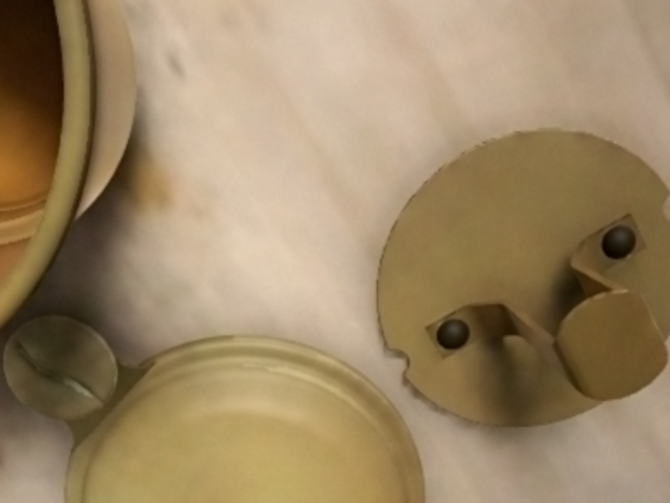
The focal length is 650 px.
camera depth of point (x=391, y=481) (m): 0.129
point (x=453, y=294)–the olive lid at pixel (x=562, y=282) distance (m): 0.020
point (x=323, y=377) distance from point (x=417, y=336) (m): 0.020
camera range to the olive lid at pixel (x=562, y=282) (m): 0.127
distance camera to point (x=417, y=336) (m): 0.127
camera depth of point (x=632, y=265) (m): 0.128
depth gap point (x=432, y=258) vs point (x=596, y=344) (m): 0.026
